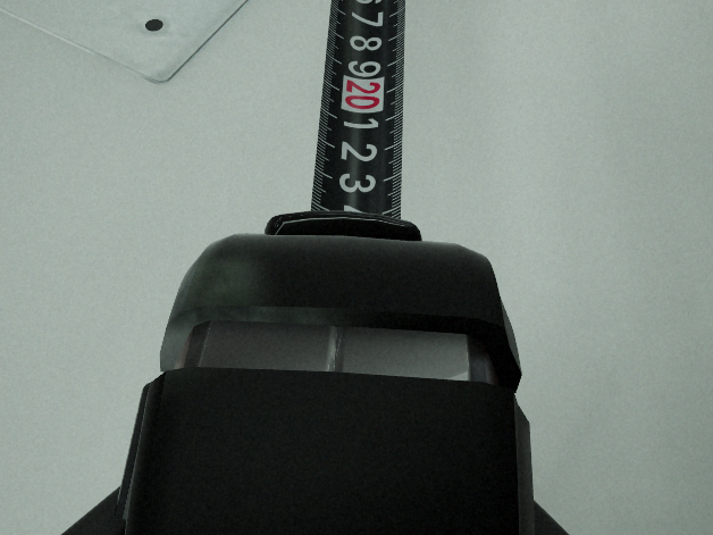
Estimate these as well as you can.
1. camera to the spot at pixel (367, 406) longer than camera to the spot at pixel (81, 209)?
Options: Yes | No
No
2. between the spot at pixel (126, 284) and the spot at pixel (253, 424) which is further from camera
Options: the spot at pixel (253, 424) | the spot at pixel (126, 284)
the spot at pixel (126, 284)
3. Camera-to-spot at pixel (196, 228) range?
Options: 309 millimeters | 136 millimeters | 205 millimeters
309 millimeters
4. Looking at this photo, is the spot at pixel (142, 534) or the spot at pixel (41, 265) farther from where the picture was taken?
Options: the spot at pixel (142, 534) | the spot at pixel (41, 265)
the spot at pixel (41, 265)
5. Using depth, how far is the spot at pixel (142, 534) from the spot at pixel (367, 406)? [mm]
24 millimeters
